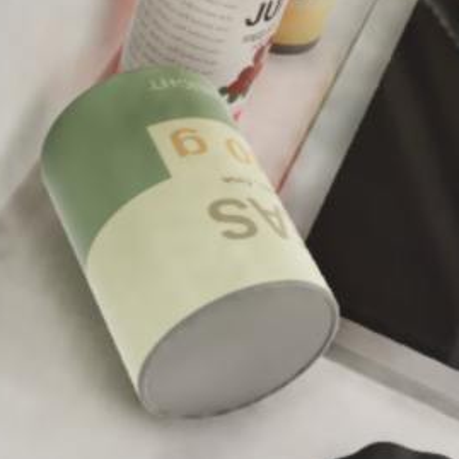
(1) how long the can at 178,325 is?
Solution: 0.071 meters
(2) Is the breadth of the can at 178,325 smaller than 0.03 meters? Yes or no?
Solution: No
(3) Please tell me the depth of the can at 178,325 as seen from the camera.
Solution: 0.223 meters
